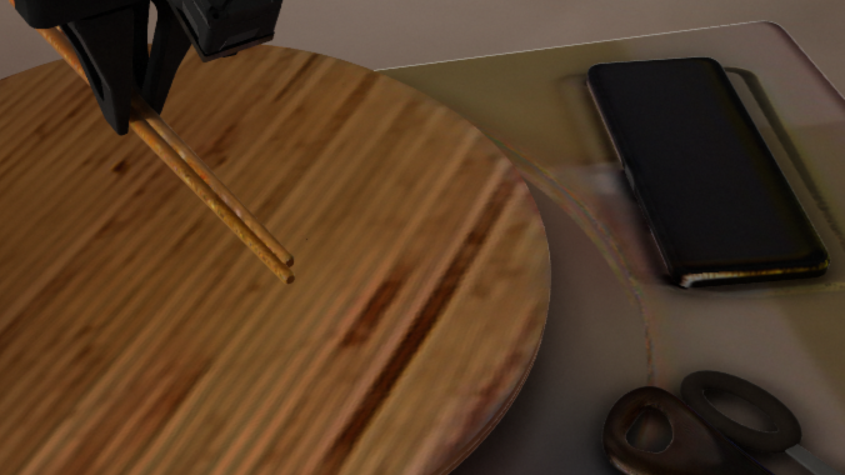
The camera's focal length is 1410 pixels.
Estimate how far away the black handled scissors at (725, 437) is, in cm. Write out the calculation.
Physical span ≈ 8.5 cm
Endpoints: (608, 411), (816, 457)
Apparent span = √((816 − 608)² + (457 − 411)²) = 213 px
Depth = focal length × physical span ÷ apparent span = 1410 × 8.5 ÷ 213 = 56.3 cm
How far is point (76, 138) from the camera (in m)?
0.713
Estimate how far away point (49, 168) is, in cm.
69.3
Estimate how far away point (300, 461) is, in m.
0.538
